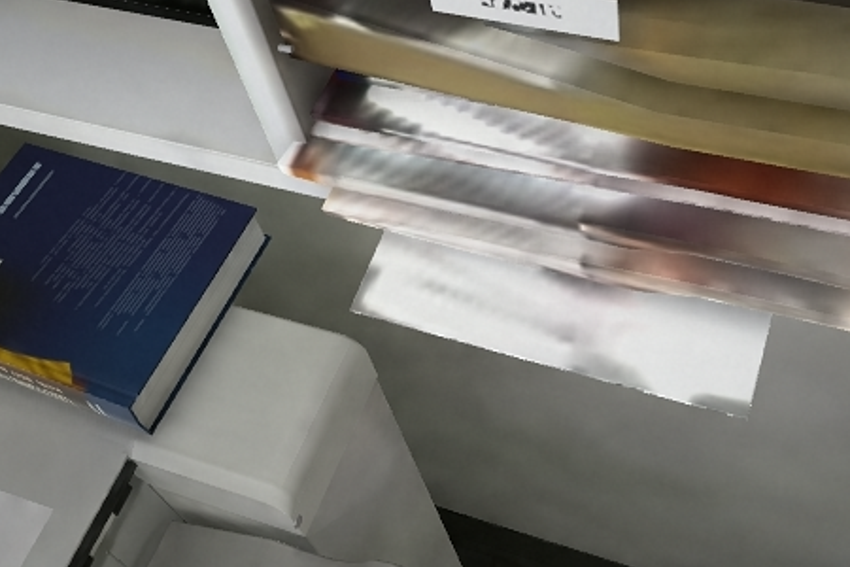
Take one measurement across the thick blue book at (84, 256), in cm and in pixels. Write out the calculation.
Real size ~ 19.4 cm
Endpoints: (34, 391), (118, 169)
Apparent size = sqrt((118 - 34)**2 + (391 - 169)**2) = 237 px
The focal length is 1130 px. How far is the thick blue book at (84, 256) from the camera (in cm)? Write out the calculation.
Depth = focal length * real size / apparent size = 1130 * 19.4 / 237 = 92.5 cm
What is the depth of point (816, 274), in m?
0.350
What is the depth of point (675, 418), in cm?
119.1
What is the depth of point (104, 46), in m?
0.498
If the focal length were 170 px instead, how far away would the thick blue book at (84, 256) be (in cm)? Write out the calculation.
Depth = focal length * real size / apparent size = 170 * 19.4 / 237 = 13.9 cm
